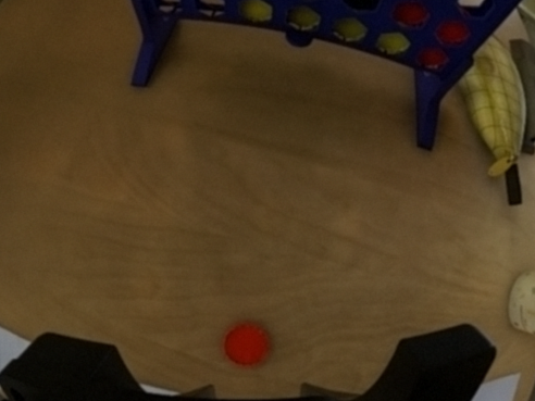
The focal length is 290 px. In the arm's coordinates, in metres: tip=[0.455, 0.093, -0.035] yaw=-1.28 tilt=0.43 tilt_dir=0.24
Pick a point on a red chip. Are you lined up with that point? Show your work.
Red chip: at (237, 343)
Going straight down, the gripper lands at: (255, 359)
Offset right in the image ~ -0.012 m
Offset up in the image ~ 0.012 m
Image right, in the arm's axes = (cos(yaw), sin(yaw)) = (cos(-1.28), sin(-1.28)) = (0.287, -0.958)
Image up, in the arm's axes = (-sin(yaw), cos(yaw)) = (0.958, 0.287)
Move = offset right * image right + offset up * image up = -0.012 * (0.287, -0.958) + 0.012 * (0.958, 0.287) = (0.008, 0.015) m
New position = tip + move = (0.455, 0.093) + (0.008, 0.015) = (0.463, 0.108) m
Length of the move = sqrt(0.008**2 + 0.015**2) = 0.017 m
Lined up (within 0.02 m)? 0.017 < 0.02, so yes
